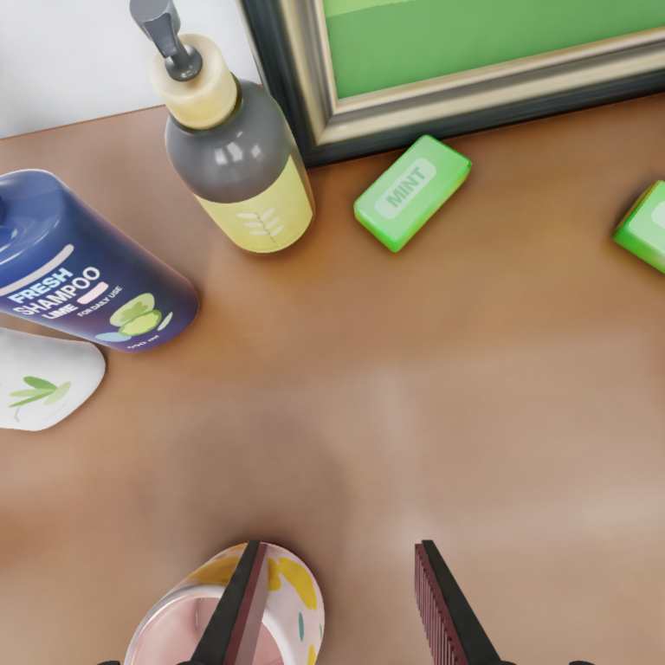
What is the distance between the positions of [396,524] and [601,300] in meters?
0.224

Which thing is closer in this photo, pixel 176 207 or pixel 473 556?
pixel 473 556

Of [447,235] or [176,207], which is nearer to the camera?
[447,235]

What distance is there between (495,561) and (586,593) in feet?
0.202

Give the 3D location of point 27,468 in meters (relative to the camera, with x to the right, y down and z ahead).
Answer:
(-0.241, 0.108, 0.385)

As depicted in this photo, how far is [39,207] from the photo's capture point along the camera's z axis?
226mm

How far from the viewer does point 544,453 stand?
13.70 inches

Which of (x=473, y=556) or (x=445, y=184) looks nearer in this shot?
(x=473, y=556)

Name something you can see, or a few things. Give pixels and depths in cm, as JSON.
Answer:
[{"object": "navy pump bottle", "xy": [54, 226], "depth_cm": 22.6}, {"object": "green mint box", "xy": [416, 191], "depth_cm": 36.8}]

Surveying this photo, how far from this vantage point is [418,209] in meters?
0.366

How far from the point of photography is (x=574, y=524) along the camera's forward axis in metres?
0.338

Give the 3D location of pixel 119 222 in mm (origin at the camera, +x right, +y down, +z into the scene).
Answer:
(-182, -93, 416)

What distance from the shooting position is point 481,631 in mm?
142

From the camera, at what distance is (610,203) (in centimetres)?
37.5

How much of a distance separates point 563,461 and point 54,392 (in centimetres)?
36.6

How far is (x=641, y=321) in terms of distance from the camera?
0.357 m

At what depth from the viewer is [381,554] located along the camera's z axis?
0.347m

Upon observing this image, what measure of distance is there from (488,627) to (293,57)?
394 millimetres
